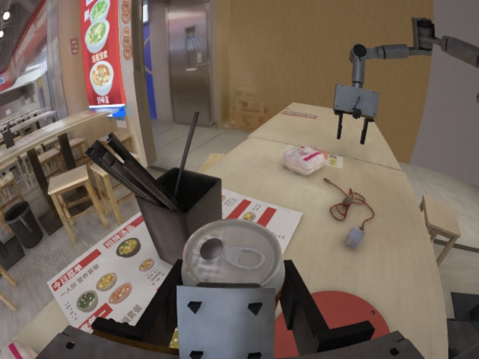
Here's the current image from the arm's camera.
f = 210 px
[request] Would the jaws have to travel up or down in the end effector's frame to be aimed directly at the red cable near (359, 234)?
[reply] down
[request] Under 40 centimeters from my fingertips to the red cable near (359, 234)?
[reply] yep
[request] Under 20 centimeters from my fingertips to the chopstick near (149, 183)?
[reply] yep
